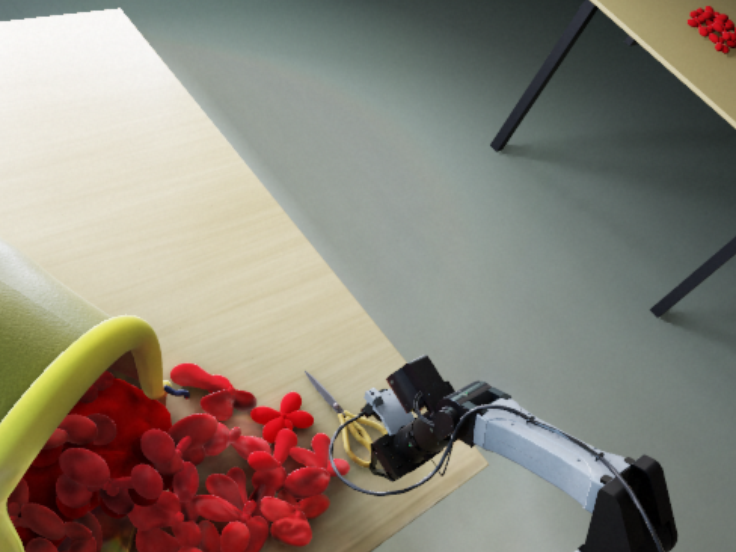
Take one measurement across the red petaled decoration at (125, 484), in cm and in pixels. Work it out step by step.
Real size: about 13.3 cm
Opposite edges: (60, 475), (162, 489)
Size in the image = sqrt((162 - 60)^2 + (489 - 475)^2) = 103 px
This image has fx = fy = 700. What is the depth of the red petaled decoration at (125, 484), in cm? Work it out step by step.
Distance from the camera = focal length * real size / size in the image = 700 * 13.3 / 103 = 90.4 cm
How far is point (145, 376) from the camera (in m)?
1.053
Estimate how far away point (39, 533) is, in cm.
90.3
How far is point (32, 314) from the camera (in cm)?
86.2
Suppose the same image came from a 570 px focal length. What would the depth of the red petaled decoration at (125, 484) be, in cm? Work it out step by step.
Distance from the camera = focal length * real size / size in the image = 570 * 13.3 / 103 = 73.6 cm
